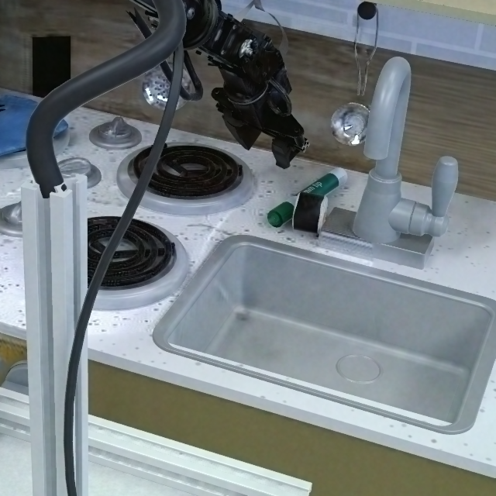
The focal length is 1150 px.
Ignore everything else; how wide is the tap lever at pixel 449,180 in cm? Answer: around 2.1 centimetres
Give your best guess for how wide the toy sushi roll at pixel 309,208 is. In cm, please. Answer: around 3.2 centimetres
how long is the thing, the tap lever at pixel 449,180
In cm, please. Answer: around 5.5 centimetres
